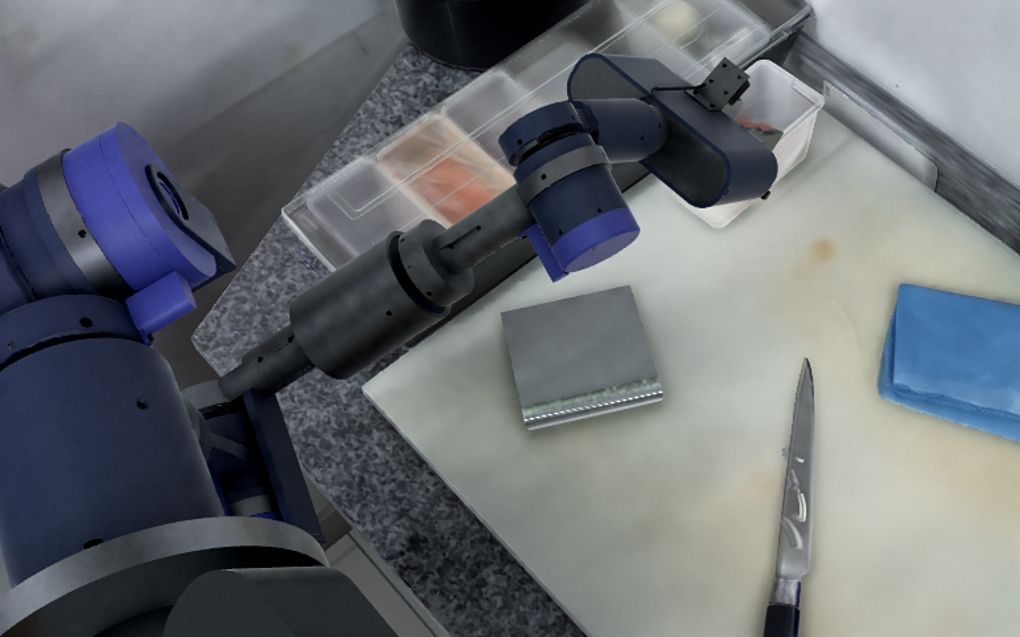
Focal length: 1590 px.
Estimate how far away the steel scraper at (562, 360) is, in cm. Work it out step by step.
Real size ≈ 11.5 cm
Edges: (514, 372), (646, 342)
Size in the image = sqrt((646 - 514)^2 + (372 - 342)^2) = 135 px
Distance from the camera = focal length * real size / size in the image = 1590 * 11.5 / 135 = 135.4 cm
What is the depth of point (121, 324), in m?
0.782
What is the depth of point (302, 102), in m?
1.712
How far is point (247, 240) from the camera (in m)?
1.791
